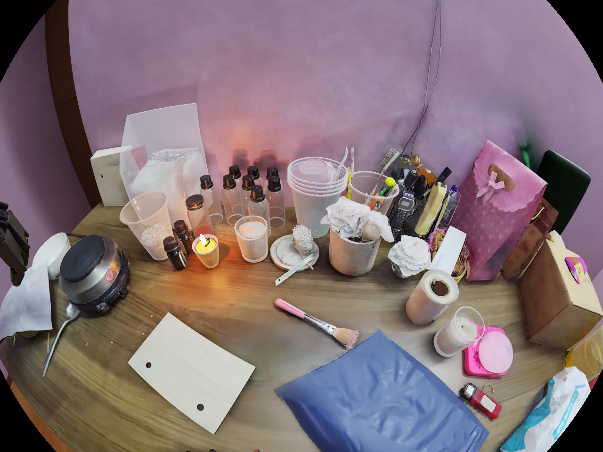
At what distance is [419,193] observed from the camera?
363 mm

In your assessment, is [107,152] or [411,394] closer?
[411,394]

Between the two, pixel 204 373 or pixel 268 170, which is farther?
pixel 268 170

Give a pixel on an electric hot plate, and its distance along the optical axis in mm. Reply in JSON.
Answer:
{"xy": [84, 278], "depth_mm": 232}

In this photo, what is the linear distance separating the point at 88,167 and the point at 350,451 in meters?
1.90

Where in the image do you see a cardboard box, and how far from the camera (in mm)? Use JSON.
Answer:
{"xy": [544, 306], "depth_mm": 216}

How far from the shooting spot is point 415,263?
0.31 meters

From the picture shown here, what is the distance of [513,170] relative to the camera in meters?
0.25

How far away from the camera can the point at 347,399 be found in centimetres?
20.5

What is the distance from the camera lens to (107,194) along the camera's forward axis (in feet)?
1.53

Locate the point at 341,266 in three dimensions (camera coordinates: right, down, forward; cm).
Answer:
(6.3, 6.3, 35.2)

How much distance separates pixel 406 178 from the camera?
34.6cm

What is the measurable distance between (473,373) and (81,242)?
656 mm

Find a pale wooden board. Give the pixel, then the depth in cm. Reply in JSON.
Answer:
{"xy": [188, 373], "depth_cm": 22.2}

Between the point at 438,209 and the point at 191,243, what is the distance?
0.43 m

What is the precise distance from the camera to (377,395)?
209mm

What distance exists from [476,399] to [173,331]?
1.401 feet

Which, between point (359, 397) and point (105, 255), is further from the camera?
point (105, 255)

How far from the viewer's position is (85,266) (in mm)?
239

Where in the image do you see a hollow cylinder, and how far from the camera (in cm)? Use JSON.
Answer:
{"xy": [434, 297], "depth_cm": 25.0}

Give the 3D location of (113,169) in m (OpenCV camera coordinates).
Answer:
(-0.462, -0.140, 0.421)
